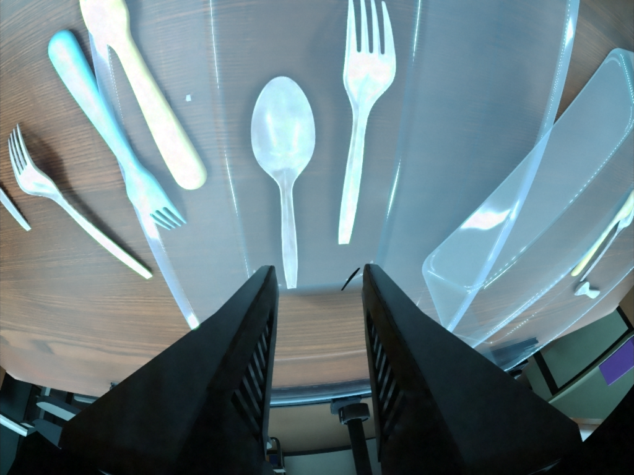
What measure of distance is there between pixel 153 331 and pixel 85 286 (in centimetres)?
9.2

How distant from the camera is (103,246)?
0.204m

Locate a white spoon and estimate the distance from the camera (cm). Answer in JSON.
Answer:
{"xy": [293, 144], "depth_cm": 15.8}

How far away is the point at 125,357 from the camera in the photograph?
0.323 meters

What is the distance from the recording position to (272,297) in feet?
0.300

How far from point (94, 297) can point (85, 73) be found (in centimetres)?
22.0

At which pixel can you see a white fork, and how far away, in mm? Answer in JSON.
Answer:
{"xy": [8, 205], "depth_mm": 155}

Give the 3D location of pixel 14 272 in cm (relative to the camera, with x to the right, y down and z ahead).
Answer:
(-32.5, 3.8, 20.6)

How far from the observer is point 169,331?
28.9cm

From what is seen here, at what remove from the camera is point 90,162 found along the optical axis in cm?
15.8

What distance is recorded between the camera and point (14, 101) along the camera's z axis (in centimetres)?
11.4

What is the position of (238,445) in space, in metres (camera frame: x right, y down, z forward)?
(-0.017, 0.046, 0.054)

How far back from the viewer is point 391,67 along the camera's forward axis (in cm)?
13.2

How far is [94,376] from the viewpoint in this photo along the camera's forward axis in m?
0.367

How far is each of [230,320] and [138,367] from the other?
0.399 metres

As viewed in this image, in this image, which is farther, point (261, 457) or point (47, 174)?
point (47, 174)

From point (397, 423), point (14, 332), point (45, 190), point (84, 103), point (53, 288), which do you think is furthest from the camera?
point (14, 332)

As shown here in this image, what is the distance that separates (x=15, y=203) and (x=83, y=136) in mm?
109

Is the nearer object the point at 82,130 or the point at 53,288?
the point at 82,130
